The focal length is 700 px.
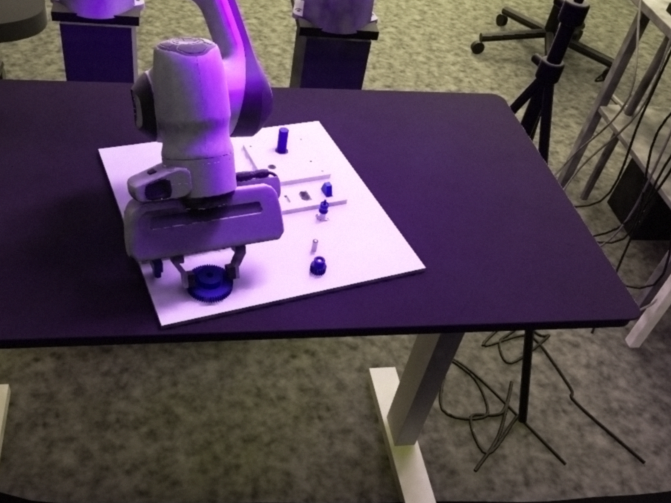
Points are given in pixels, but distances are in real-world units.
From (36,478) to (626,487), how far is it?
53.24 inches

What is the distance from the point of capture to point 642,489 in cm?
169.2

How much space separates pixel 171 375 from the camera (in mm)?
1707

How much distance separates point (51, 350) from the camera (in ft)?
5.581

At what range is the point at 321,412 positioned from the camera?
1699mm

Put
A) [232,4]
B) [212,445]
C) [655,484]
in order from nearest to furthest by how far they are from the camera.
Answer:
[232,4], [212,445], [655,484]

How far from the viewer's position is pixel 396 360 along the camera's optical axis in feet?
6.099

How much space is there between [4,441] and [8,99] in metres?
0.779

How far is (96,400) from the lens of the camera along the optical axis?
63.72 inches

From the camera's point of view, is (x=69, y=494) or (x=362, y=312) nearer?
(x=362, y=312)

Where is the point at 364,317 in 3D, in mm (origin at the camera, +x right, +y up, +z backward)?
(38, -88, -932)

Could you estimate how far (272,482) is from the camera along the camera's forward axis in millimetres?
1540

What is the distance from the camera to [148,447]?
1.551m

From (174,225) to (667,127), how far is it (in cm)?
192.6

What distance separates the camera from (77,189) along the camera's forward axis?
103.0cm

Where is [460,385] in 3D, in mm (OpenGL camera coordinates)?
(324, -348, -1833)

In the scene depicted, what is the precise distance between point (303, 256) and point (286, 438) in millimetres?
775

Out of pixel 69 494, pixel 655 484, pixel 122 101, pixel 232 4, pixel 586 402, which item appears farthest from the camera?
pixel 586 402

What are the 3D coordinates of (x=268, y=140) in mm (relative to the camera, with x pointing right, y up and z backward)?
(-112, 184, -1171)

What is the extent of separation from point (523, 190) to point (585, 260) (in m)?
0.174

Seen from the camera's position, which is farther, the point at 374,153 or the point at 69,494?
the point at 69,494

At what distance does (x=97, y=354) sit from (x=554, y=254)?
3.755 feet

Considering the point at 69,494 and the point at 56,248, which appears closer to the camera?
the point at 56,248
